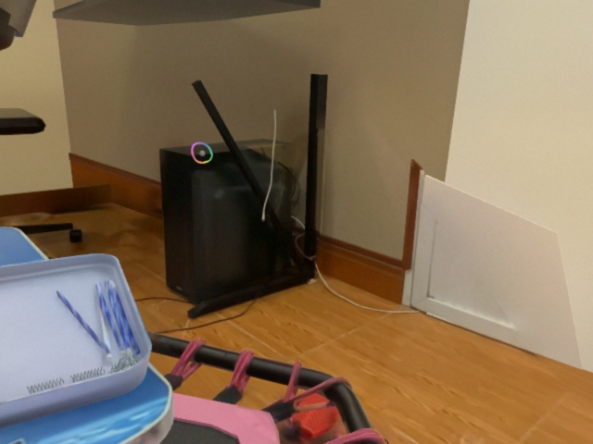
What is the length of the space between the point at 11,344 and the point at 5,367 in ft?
0.087

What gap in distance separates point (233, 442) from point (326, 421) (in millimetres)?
458

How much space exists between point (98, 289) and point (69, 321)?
1.67 inches

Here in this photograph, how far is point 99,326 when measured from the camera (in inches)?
12.99

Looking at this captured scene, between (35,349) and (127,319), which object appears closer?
(35,349)

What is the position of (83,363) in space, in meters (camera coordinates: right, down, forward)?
(-0.133, 0.088, 0.288)

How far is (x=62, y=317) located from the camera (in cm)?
33.9

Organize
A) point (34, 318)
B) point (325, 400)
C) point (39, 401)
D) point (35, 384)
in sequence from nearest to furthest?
point (39, 401)
point (35, 384)
point (34, 318)
point (325, 400)

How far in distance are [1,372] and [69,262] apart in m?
0.141

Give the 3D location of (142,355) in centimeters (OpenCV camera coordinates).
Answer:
(-9.8, 8.5, 29.4)

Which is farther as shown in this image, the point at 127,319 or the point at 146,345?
the point at 127,319

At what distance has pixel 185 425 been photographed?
0.561 metres

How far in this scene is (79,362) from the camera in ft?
0.949

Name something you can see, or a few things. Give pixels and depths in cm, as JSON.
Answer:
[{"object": "thin blue ink refill", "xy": [102, 306], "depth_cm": 34.6}]

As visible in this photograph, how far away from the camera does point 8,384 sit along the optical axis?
267 millimetres

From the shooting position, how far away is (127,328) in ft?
1.044

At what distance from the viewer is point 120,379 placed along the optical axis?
10.17 inches

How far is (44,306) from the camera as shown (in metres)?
0.353
